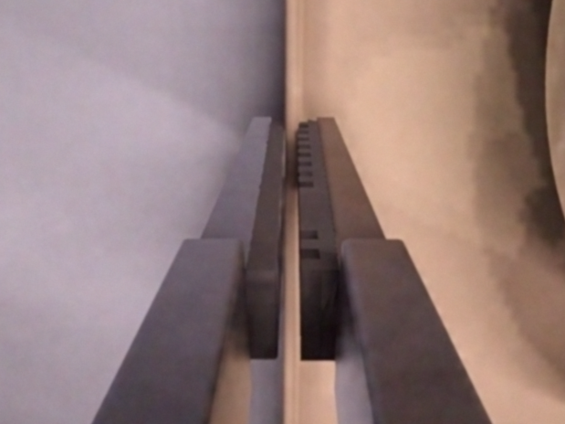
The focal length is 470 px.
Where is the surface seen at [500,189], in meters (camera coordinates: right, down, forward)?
(0.053, -0.006, 0.114)

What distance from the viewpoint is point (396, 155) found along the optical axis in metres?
0.11

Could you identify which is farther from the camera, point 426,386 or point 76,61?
point 76,61

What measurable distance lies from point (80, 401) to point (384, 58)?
0.11m

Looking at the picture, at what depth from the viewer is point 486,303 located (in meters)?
0.12

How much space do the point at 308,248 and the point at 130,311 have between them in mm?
80

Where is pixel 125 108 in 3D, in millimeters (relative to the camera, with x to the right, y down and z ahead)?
(-36, -24, 107)

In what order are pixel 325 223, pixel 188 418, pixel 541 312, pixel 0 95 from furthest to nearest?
pixel 541 312 > pixel 0 95 > pixel 325 223 > pixel 188 418

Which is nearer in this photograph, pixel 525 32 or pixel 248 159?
pixel 248 159

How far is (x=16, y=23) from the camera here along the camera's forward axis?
0.328 feet

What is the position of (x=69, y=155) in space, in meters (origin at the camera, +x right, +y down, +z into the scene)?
(-0.048, -0.013, 0.107)

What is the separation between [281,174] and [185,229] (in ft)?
0.17

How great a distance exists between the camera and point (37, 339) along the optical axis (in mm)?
114

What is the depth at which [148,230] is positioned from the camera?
0.372 feet

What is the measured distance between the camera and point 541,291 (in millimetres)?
122

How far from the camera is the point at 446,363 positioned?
3.0cm

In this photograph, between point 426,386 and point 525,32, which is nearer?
point 426,386

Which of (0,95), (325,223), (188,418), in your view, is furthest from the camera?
(0,95)

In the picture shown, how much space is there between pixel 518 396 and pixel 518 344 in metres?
0.01

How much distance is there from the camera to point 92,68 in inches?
4.10

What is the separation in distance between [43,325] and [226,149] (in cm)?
6.1

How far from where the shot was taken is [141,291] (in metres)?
0.12

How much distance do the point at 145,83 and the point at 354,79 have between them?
0.05 metres
